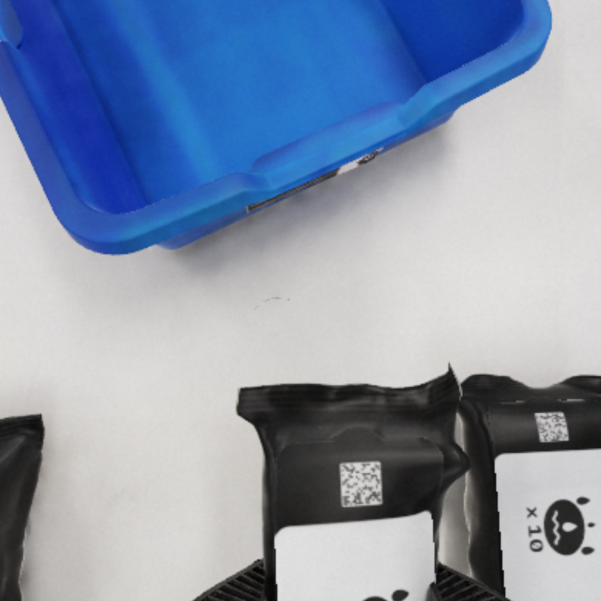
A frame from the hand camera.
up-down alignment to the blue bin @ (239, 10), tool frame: Up: 305 millimeters.
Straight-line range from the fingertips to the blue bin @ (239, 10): 333 millimeters.
